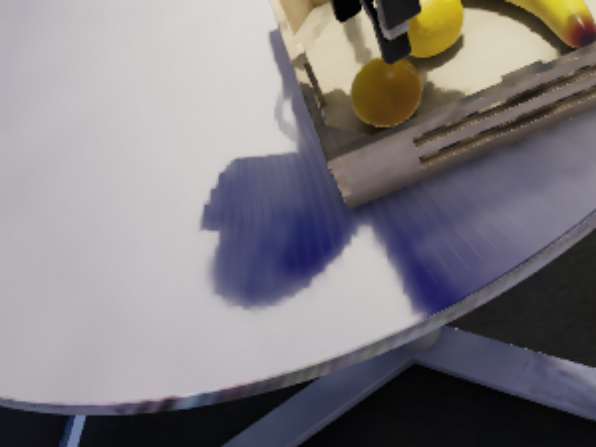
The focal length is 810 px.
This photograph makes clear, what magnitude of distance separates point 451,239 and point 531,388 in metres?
0.77

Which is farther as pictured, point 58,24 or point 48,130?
point 58,24

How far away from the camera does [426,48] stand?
66.6 cm

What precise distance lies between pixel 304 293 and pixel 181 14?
0.44 metres

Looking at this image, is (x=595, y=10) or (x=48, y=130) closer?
(x=595, y=10)

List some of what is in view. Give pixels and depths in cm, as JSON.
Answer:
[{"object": "yellow round fruit", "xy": [384, 90], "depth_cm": 61.2}]

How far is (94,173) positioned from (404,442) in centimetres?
75.4

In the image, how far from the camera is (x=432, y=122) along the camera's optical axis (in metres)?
0.57

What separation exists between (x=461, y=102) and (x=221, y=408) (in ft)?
3.33

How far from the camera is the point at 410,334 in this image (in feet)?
1.73

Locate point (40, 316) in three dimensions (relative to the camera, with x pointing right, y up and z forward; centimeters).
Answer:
(-20.4, -7.4, 65.3)

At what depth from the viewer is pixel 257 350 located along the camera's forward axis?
55.4cm

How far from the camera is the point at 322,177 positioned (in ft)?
2.11

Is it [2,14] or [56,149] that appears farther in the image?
[2,14]

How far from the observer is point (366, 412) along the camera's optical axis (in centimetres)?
134.5

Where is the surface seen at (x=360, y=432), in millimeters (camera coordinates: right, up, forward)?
(104, -345, 1325)

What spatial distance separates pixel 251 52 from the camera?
79.4 centimetres

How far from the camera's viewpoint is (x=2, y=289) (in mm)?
692
